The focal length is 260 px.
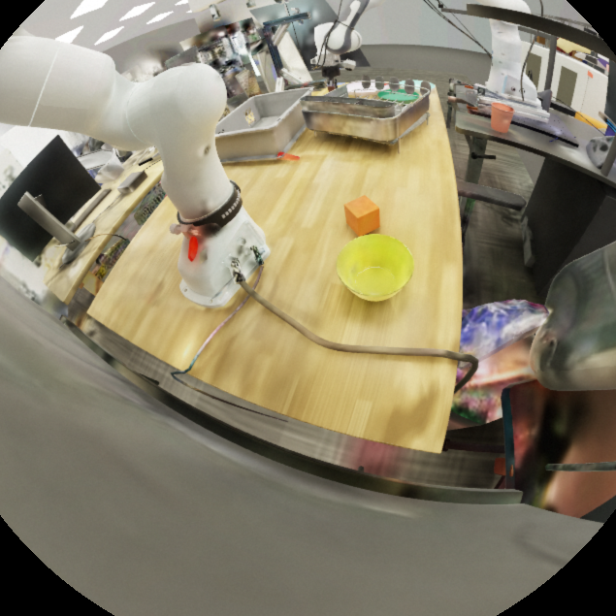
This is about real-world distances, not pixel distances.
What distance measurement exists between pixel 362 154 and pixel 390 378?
1.968 ft

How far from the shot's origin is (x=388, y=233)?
49.1cm

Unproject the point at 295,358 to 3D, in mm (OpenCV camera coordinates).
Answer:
(-20, 80, 414)

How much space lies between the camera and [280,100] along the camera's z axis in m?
0.824

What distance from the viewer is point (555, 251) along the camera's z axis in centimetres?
81.0

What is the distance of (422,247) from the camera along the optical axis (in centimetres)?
45.8

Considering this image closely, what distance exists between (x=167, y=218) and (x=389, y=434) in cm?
79.4

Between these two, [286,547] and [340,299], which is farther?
[340,299]

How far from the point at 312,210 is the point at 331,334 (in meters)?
0.301

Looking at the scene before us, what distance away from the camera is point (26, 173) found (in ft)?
1.672

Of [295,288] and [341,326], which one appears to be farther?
[295,288]

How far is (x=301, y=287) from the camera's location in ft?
1.556

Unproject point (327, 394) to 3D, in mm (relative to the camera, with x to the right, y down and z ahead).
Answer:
(28, 127, 376)

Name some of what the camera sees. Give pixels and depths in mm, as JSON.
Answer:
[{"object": "dish rack", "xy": [348, 126], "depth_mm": 586}, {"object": "yellow green bowl", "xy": [386, 267], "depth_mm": 450}, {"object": "small orange block", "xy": [362, 210], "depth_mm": 461}, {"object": "red cup", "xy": [499, 121], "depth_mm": 498}]

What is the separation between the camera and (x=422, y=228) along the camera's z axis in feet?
1.573

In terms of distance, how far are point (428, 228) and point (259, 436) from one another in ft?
3.313

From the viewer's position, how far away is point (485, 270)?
1157 millimetres

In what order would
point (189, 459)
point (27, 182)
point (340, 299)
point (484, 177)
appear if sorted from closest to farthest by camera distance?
1. point (189, 459)
2. point (340, 299)
3. point (27, 182)
4. point (484, 177)
